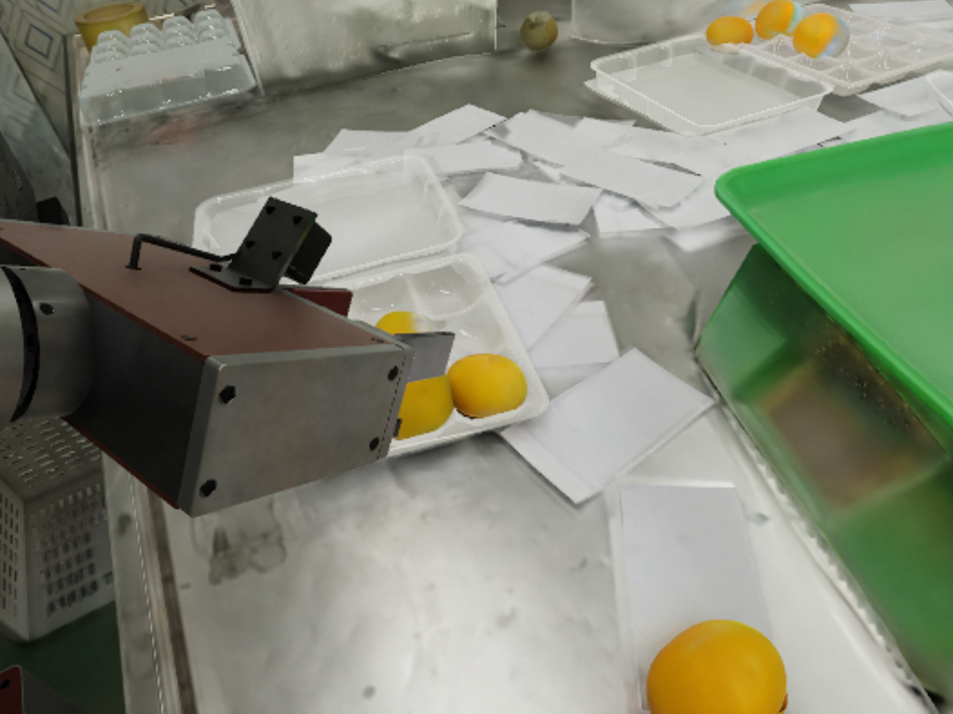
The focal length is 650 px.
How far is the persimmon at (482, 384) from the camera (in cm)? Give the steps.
Real size ≈ 4.5 cm
Edges: (451, 392), (524, 375)
Size in pixels = √((524 − 451)² + (392 − 375)²) = 75 px
Distance from the camera = focal length × real size ÷ size in pixels = 650 × 4.5 ÷ 75 = 39.0 cm
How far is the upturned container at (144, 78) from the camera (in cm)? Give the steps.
Real size ≈ 19.4 cm
Edges: (81, 83), (238, 48)
Size in pixels = √((238 − 81)² + (83 − 48)²) = 161 px
Distance from the camera = focal length × real size ÷ size in pixels = 650 × 19.4 ÷ 161 = 78.3 cm
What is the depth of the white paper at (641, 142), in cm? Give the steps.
Real size ≈ 11.3 cm
Edges: (574, 131), (685, 150)
Size in pixels = √((685 − 574)² + (150 − 131)²) = 113 px
Distance from the camera = focal length × real size ÷ size in pixels = 650 × 11.3 ÷ 113 = 65.0 cm
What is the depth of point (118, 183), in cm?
69.7
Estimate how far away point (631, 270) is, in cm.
50.4
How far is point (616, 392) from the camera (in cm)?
41.1
